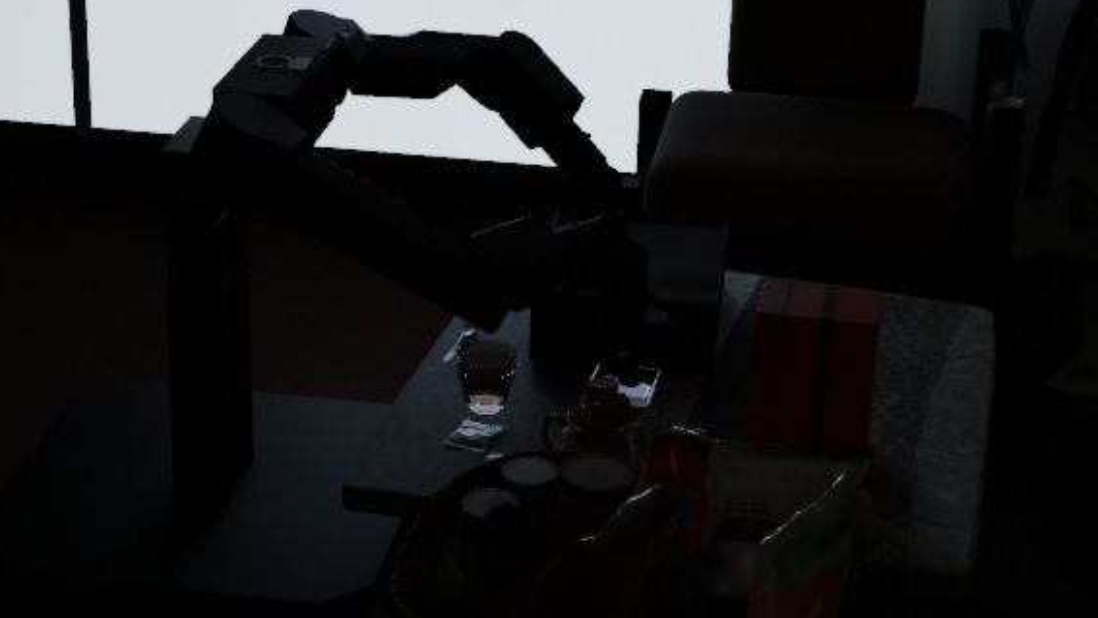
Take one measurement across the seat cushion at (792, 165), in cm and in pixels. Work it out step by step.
Actual size ≈ 58.8 cm
Opposite edges: (654, 155), (971, 180)
Apparent size = sqrt((971 - 654)^2 + (180 - 155)^2) = 318 px
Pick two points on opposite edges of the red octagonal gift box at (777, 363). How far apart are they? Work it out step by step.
Actual size ≈ 8.5 cm
Opposite edges: (751, 361), (815, 368)
Apparent size = sqrt((815 - 751)^2 + (368 - 361)^2) = 64 px
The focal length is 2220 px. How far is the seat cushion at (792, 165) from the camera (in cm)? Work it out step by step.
Depth = focal length * actual size / apparent size = 2220 * 58.8 / 318 = 410.5 cm
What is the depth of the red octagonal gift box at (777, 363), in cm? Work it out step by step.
Depth = focal length * actual size / apparent size = 2220 * 8.5 / 64 = 294.8 cm
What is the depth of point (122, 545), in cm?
318.3
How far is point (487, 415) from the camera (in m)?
3.213
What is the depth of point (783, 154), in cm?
412.8
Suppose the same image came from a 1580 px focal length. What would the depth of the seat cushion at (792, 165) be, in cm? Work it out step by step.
Depth = focal length * actual size / apparent size = 1580 * 58.8 / 318 = 292.2 cm
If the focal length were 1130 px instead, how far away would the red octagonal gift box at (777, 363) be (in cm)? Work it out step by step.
Depth = focal length * actual size / apparent size = 1130 * 8.5 / 64 = 150.1 cm
